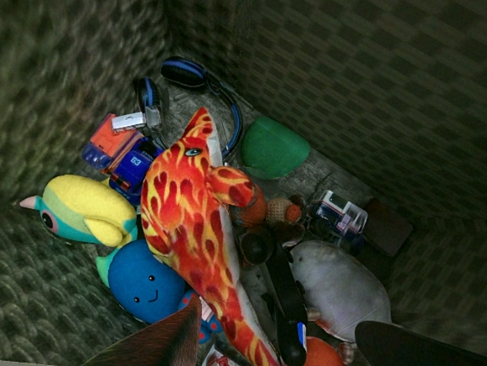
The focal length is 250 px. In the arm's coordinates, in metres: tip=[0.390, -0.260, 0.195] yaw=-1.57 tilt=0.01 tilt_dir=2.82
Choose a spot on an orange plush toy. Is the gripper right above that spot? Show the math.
Orange plush toy: at (172, 191)
Spot straight below the gripper: (249, 256)
Gap right in the image: about -0.090 m
Gap up in the image: about 0.074 m
Image right, in the arm's axes = (cos(yaw), sin(yaw)) = (cos(-1.57), sin(-1.57)) = (0.001, -1.000)
Image up, in the arm's axes = (-sin(yaw), cos(yaw)) = (1.000, 0.001)
Move = gap right * image right + gap up * image up = -0.090 * (0.001, -1.000) + 0.074 * (1.000, 0.001) = (0.074, 0.090) m
New position = tip + move = (0.390, -0.260) + (0.074, 0.090) = (0.464, -0.170) m
Distance to move = sqrt(0.074^2 + 0.090^2) = 0.117 m
Lined up (within 0.02 m)? 0.117 >= 0.02, so no
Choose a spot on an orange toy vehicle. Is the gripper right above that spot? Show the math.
Orange toy vehicle: at (108, 140)
Spot straight below the gripper: (249, 256)
Gap right in the image: about -0.197 m
Gap up in the image: about 0.141 m
Image right, in the arm's axes = (cos(yaw), sin(yaw)) = (cos(-1.57), sin(-1.57)) = (0.001, -1.000)
Image up, in the arm's axes = (-sin(yaw), cos(yaw)) = (1.000, 0.001)
Move = gap right * image right + gap up * image up = -0.197 * (0.001, -1.000) + 0.141 * (1.000, 0.001) = (0.141, 0.197) m
New position = tip + move = (0.390, -0.260) + (0.141, 0.197) = (0.531, -0.063) m
Distance to move = sqrt(0.141^2 + 0.197^2) = 0.242 m
Lined up (within 0.02 m)? 0.242 >= 0.02, so no
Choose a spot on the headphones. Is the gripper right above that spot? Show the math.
Headphones: at (178, 70)
Spot straight below the gripper: (249, 256)
Gap right in the image: about -0.111 m
Gap up in the image: about 0.249 m
Image right, in the arm's axes = (cos(yaw), sin(yaw)) = (cos(-1.57), sin(-1.57)) = (0.001, -1.000)
Image up, in the arm's axes = (-sin(yaw), cos(yaw)) = (1.000, 0.001)
Move = gap right * image right + gap up * image up = -0.111 * (0.001, -1.000) + 0.249 * (1.000, 0.001) = (0.249, 0.111) m
New position = tip + move = (0.390, -0.260) + (0.249, 0.111) = (0.639, -0.149) m
Distance to move = sqrt(0.249^2 + 0.111^2) = 0.273 m
Lined up (within 0.02 m)? 0.273 >= 0.02, so no
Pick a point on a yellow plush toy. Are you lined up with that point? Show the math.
Yellow plush toy: at (72, 212)
Spot straight below the gripper: (249, 256)
Gap right in the image: about -0.213 m
Gap up in the image: about 0.045 m
Image right, in the arm's axes = (cos(yaw), sin(yaw)) = (cos(-1.57), sin(-1.57)) = (0.001, -1.000)
Image up, in the arm's axes = (-sin(yaw), cos(yaw)) = (1.000, 0.001)
Move = gap right * image right + gap up * image up = -0.213 * (0.001, -1.000) + 0.045 * (1.000, 0.001) = (0.045, 0.213) m
New position = tip + move = (0.390, -0.260) + (0.045, 0.213) = (0.435, -0.047) m
Distance to move = sqrt(0.045^2 + 0.213^2) = 0.218 m
Lined up (within 0.02 m)? 0.218 >= 0.02, so no
